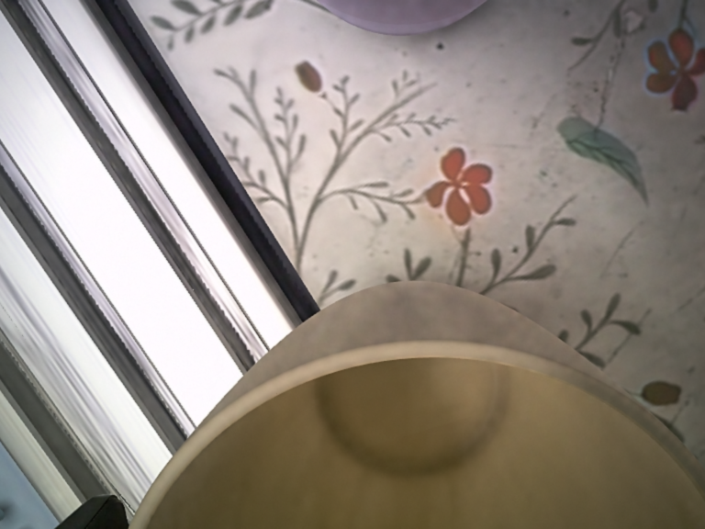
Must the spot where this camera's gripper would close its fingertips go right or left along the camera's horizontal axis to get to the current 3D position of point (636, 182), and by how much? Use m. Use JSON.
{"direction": "right", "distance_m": 0.067}

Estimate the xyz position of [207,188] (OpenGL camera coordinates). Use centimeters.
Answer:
(-3.9, 2.1, -17.8)

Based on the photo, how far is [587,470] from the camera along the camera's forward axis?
125mm

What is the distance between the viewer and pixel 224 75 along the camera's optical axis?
0.171 meters

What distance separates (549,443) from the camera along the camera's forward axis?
14.5 cm

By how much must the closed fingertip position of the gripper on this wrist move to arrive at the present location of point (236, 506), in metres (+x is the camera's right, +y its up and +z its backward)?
(-0.031, -0.005, -0.020)

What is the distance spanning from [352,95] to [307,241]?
0.041m

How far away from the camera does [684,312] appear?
0.172 m

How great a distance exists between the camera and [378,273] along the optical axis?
0.578 ft

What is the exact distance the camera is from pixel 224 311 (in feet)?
0.618

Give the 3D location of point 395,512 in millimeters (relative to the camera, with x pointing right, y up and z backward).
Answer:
(11, -63, -164)

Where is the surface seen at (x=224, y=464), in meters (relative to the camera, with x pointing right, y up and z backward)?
(-0.023, -0.036, -0.116)

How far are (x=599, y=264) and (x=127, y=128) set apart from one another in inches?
5.23

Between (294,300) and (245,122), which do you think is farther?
(294,300)

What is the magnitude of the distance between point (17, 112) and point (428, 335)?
0.151 m

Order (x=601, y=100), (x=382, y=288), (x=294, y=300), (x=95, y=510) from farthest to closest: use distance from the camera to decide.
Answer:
(x=294, y=300), (x=601, y=100), (x=382, y=288), (x=95, y=510)

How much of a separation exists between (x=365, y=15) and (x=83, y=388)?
12.9cm

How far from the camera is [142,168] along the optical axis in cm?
18.4

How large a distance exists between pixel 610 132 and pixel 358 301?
0.100m

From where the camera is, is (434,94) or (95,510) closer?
(95,510)

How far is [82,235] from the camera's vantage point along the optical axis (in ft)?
0.590

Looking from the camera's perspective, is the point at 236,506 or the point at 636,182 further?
the point at 636,182

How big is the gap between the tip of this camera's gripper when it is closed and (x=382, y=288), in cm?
4.0

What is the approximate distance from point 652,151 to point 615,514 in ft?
0.321

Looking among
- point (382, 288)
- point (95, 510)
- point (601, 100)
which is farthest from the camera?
point (601, 100)

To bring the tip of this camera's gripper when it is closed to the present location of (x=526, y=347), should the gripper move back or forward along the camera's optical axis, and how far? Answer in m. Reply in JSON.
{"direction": "back", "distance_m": 0.031}

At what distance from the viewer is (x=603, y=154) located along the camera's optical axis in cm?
16.8
